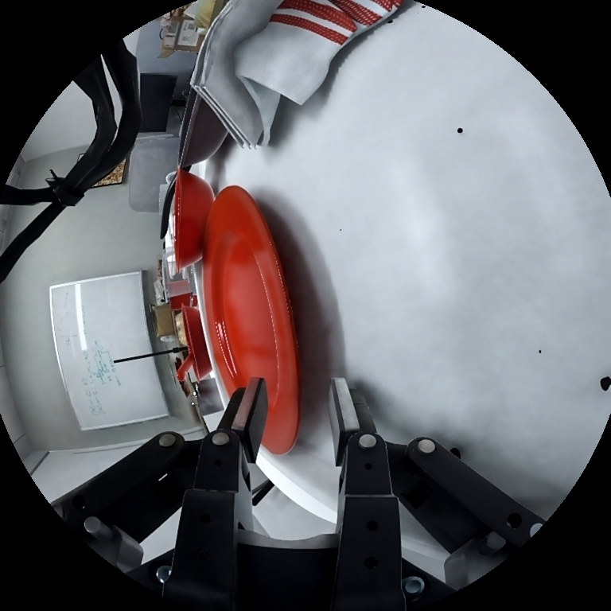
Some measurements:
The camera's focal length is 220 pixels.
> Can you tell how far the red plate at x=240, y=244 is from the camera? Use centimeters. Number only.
19.7
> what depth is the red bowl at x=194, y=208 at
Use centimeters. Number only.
23.3
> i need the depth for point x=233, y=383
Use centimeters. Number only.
26.0
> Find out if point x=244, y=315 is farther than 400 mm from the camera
No.
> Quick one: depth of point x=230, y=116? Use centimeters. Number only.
9.7
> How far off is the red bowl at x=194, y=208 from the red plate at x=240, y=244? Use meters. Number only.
0.105
